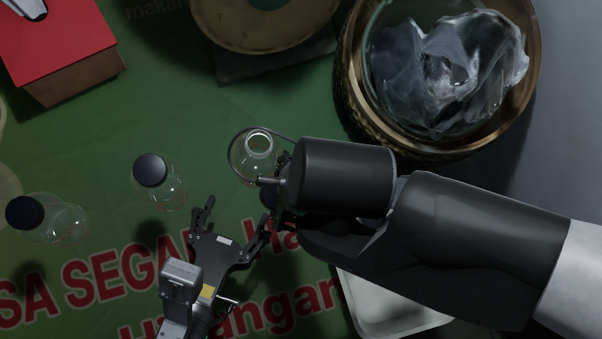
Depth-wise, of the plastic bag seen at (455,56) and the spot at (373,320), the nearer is the plastic bag seen at (455,56).
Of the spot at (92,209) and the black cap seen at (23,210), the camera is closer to the black cap seen at (23,210).
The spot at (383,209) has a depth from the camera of 511 mm.
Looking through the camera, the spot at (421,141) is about 1029 mm away.
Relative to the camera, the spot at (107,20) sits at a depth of 1022 mm.
